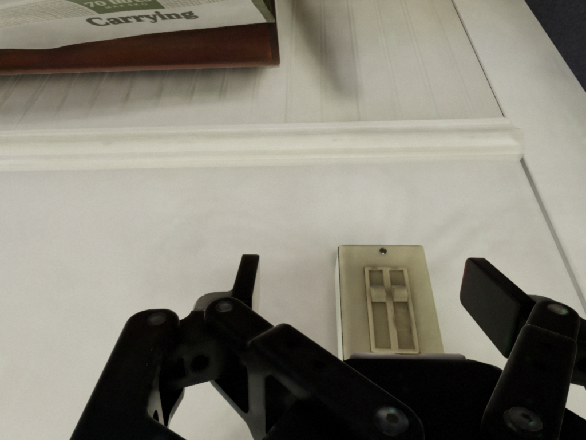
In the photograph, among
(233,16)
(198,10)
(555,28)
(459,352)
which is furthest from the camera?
(555,28)

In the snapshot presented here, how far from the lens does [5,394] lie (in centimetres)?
30.4

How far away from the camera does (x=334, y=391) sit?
0.245 feet

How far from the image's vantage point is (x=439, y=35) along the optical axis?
0.546 metres

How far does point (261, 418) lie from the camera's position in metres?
0.095

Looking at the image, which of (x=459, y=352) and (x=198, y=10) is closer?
(x=459, y=352)

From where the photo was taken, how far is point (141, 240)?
0.381 meters

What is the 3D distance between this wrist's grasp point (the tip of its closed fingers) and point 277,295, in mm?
181

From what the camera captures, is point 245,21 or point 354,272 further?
point 245,21

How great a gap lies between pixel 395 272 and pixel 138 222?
0.269 metres

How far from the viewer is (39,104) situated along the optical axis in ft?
1.666

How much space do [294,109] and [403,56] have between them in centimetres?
18.5

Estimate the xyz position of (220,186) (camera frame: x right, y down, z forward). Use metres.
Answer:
(-0.082, -0.038, 0.415)

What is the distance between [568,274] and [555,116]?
0.209 meters

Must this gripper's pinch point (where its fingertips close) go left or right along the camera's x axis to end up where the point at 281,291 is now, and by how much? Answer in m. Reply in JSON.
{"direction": "left", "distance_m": 0.039}

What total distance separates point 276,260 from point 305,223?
0.051m

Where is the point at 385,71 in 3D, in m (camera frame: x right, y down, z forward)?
(0.126, -0.203, 0.505)

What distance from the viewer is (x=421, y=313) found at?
27.1 centimetres

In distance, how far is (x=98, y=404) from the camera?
0.246 feet

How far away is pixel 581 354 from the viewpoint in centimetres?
10.8

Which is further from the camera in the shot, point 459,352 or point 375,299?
point 459,352

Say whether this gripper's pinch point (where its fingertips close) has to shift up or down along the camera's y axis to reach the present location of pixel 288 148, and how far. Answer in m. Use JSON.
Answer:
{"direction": "up", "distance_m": 0.100}

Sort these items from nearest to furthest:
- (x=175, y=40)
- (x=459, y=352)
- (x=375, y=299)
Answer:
1. (x=375, y=299)
2. (x=459, y=352)
3. (x=175, y=40)

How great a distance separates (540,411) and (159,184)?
1.349 feet

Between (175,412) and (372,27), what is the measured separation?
0.568 m

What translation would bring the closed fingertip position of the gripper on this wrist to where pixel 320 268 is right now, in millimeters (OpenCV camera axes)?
(-2, 27, 182)

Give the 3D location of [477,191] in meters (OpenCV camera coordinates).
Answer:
(0.195, -0.030, 0.391)
